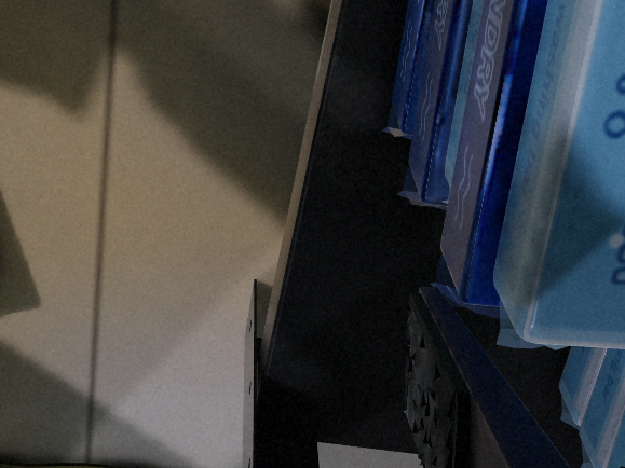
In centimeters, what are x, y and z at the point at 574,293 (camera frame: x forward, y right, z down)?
(20.2, 5.2, 1.2)

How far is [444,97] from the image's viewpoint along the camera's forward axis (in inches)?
10.83

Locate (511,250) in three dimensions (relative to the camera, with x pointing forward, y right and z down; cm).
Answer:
(21.4, 4.2, 0.4)

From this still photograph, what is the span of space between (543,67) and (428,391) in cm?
7.1

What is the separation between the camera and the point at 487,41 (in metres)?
0.227

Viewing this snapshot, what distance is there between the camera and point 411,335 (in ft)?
0.628

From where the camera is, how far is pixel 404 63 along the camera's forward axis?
34.3 cm

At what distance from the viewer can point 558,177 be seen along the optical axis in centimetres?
19.2

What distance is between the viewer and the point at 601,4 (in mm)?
178

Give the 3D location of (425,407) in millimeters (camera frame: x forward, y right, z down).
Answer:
(177, 20, 30)

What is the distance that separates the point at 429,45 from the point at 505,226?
0.091 metres

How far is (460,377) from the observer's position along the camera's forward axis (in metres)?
0.154

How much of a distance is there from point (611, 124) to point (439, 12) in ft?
0.344

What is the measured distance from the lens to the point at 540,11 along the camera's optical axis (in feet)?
0.681

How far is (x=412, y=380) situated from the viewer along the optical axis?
0.192 m

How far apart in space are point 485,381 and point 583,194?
0.187 ft

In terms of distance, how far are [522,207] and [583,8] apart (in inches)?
1.73
